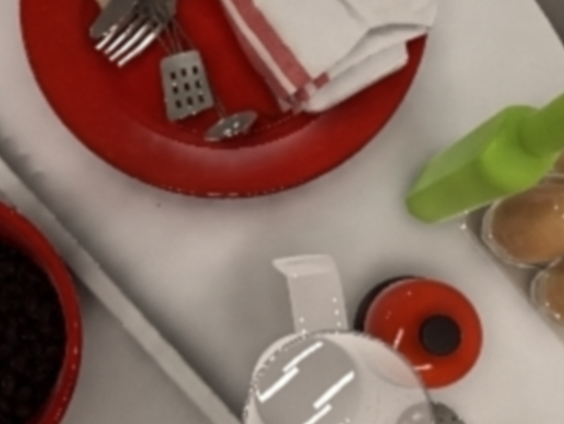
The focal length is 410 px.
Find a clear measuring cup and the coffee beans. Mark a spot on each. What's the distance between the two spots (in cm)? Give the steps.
Clear measuring cup: at (343, 422), depth ≈ 25.3 cm
Coffee beans: at (40, 330), depth ≈ 22.5 cm
Difference in the image plane ≈ 18.6 cm
Depth difference = 25.3 − 22.5 = 2.8 cm
Total distance = √(difference in the image plane² + depth difference²) = √(18.6² + 2.8²) = 18.8 cm
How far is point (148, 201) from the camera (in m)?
0.268
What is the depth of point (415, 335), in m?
0.224
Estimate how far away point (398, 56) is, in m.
0.237
